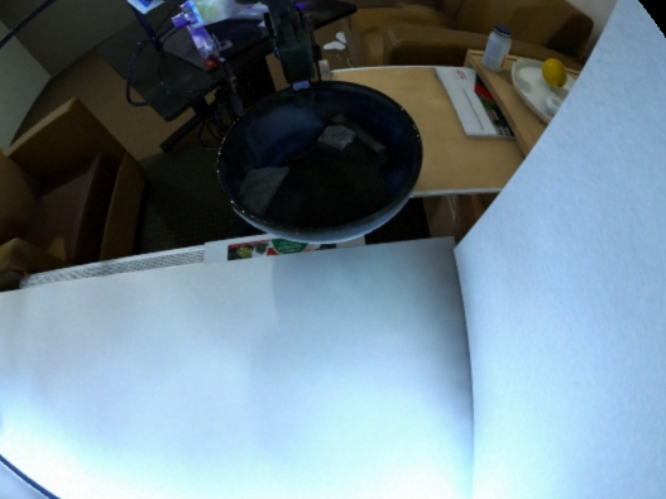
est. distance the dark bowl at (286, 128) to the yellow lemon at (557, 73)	23.9 inches.
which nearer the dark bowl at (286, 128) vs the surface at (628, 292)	The surface at (628, 292).
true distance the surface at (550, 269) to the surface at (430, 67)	23.5 inches.
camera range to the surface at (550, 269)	5.7 inches.
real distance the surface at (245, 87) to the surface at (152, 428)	30.5 inches.
